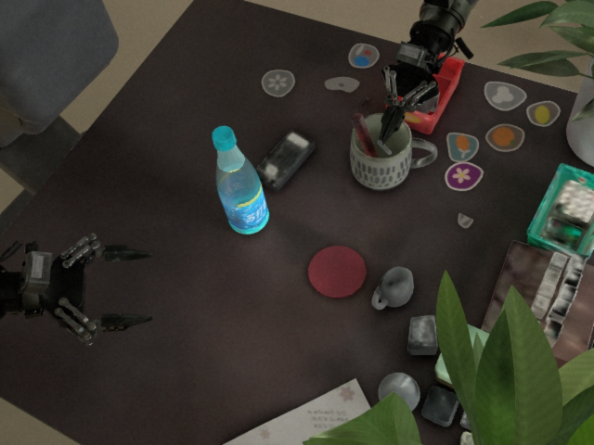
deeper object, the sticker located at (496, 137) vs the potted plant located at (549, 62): the sticker
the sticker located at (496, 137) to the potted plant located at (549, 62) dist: 8 inches
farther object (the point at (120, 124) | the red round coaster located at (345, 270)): the point at (120, 124)
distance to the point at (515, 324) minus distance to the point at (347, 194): -23 inches
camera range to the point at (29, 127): 39 inches
